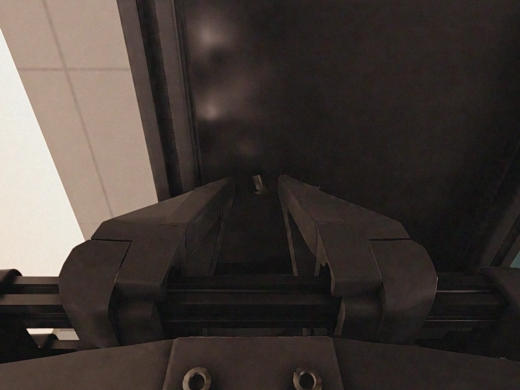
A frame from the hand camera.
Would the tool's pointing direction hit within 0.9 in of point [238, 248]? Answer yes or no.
no

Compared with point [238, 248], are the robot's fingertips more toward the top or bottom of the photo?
top

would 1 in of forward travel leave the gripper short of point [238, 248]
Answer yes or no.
no

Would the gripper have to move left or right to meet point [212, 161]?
left

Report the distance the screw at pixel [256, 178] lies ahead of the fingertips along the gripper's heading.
0.3 in

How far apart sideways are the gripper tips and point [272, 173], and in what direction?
0.3 in to the right

